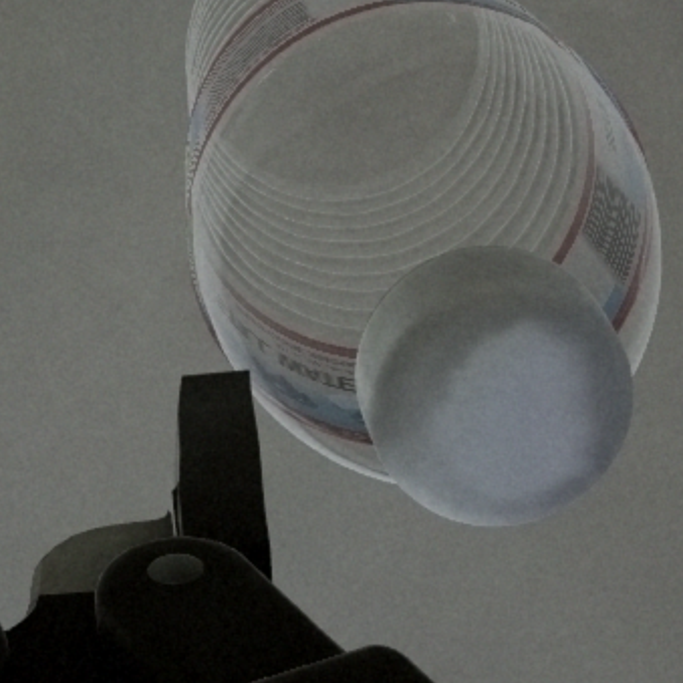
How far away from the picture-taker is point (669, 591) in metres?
0.413

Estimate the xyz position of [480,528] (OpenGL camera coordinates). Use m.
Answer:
(0.033, -0.044, -0.401)

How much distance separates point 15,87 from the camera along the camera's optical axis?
0.348 metres

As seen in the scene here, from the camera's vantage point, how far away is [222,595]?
117 mm

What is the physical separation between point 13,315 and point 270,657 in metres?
0.269

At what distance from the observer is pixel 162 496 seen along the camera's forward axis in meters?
0.388

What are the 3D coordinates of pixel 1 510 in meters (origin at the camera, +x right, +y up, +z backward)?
(-0.080, -0.040, -0.385)

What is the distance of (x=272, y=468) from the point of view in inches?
15.30

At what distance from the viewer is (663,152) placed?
0.369m

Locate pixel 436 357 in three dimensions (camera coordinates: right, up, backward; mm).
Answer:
(10, -2, -167)

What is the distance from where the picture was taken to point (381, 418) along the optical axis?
0.556 feet

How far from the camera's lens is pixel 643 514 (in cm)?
40.4

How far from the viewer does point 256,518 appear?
0.134 m

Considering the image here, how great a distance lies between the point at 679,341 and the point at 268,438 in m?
0.098
